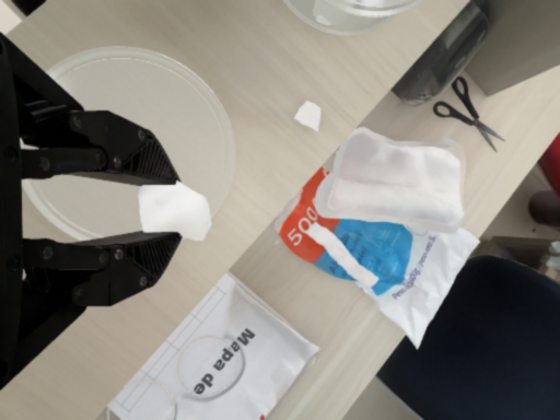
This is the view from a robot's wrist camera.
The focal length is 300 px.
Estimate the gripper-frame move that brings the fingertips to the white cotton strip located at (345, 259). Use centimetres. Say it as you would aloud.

Sixteen centimetres right, then nine centimetres down, then thirty-two centimetres forward.

